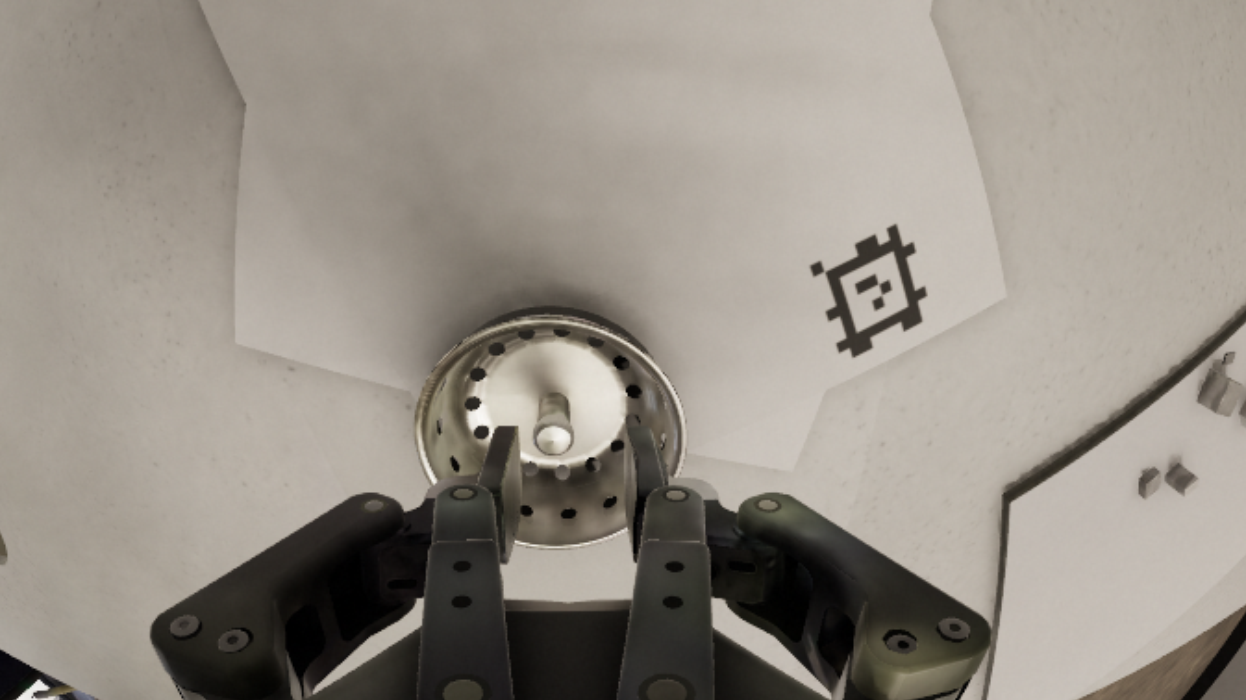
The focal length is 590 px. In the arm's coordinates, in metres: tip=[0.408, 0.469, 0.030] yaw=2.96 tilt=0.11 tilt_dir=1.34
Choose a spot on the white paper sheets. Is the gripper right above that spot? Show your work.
White paper sheets: at (635, 117)
Spot straight below the gripper: (575, 403)
Error right in the picture ≈ 0.019 m
Error up in the picture ≈ 0.093 m
Picture right, in the arm's axes = (cos(yaw), sin(yaw)) = (cos(2.96), sin(2.96)) = (-0.984, 0.181)
Picture up, in the arm's axes = (-sin(yaw), cos(yaw)) = (-0.181, -0.984)
Move = error right × picture right + error up × picture up = 0.019 × (-0.984, 0.181) + 0.093 × (-0.181, -0.984) = (-0.036, -0.088) m
New position = tip + move = (0.408, 0.469) + (-0.036, -0.088) = (0.372, 0.381) m
Distance to move = √((-0.036)² + (-0.088)²) = 0.095 m
Lined up (within 0.02 m)? 0.095 ≥ 0.02, so no
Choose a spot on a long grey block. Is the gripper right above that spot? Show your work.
Long grey block: at (1245, 410)
Spot straight below the gripper: (575, 403)
Error right in the picture ≈ 0.418 m
Error up in the picture ≈ -0.030 m
Picture right, in the arm's axes = (cos(yaw), sin(yaw)) = (cos(2.96), sin(2.96)) = (-0.984, 0.181)
Picture up, in the arm's axes = (-sin(yaw), cos(yaw)) = (-0.181, -0.984)
Move = error right × picture right + error up × picture up = 0.418 × (-0.984, 0.181) + (-0.030) × (-0.181, -0.984) = (-0.406, 0.105) m
New position = tip + move = (0.408, 0.469) + (-0.406, 0.105) = (0.002, 0.574) m
Distance to move = √((-0.406)² + 0.105²) = 0.419 m
Lined up (within 0.02 m)? 0.419 ≥ 0.02, so no
